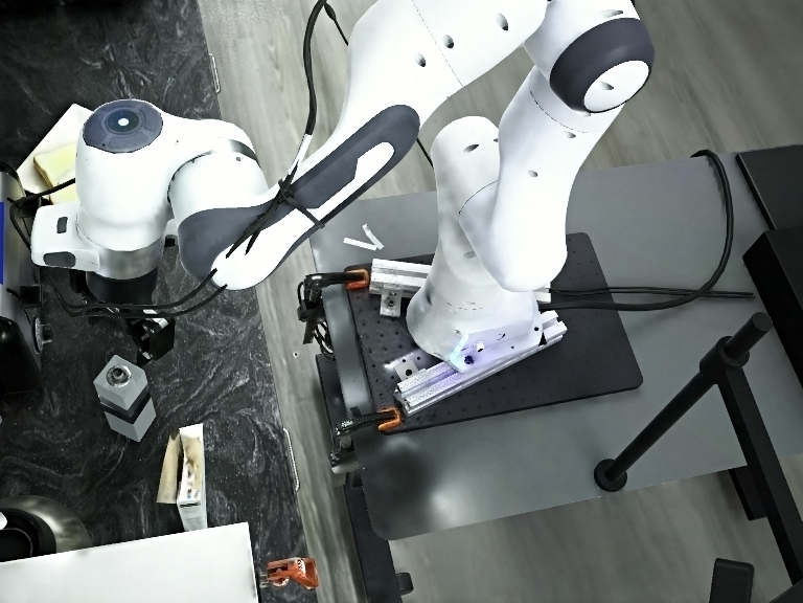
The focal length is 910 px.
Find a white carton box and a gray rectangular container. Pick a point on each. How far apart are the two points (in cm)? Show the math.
White carton box: pixel (190, 443), depth ≈ 109.5 cm
Gray rectangular container: pixel (130, 396), depth ≈ 114.2 cm
Gap in the image plane ≈ 10.1 cm
Depth gap = 114.2 - 109.5 = 4.7 cm
Total distance = sqrt(gap in the image plane^2 + depth gap^2) = sqrt(10.1^2 + 4.7^2) = 11.1 cm
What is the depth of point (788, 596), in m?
0.914
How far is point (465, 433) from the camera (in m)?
1.457
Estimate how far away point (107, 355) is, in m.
1.314
